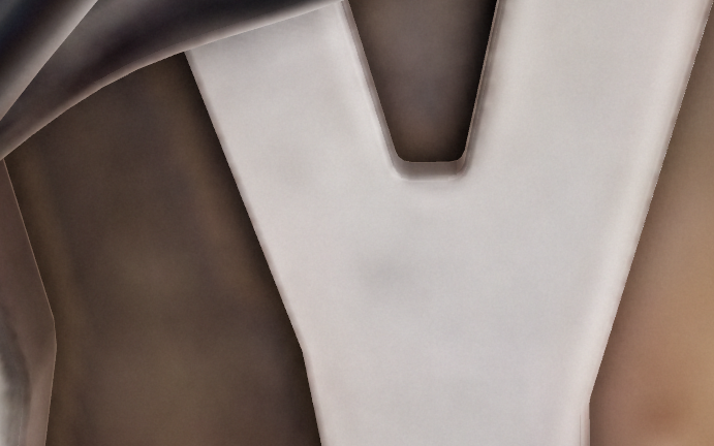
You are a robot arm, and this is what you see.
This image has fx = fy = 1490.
the point at (347, 421) range from camera: 11.2 cm
the point at (430, 9)/the point at (10, 27) farther from lens: the point at (430, 9)
3D distance between the point at (557, 65) and the point at (347, 421): 3.2 cm
